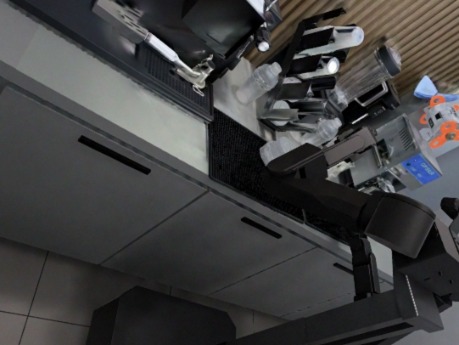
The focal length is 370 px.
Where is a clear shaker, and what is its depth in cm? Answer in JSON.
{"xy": [255, 82], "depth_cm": 132.7}
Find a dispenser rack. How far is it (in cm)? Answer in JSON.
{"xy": [309, 84], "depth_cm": 129.9}
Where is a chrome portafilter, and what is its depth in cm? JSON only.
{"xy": [192, 75], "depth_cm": 113.3}
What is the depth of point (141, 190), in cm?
112.7
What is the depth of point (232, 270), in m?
1.64
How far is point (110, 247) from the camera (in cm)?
140.8
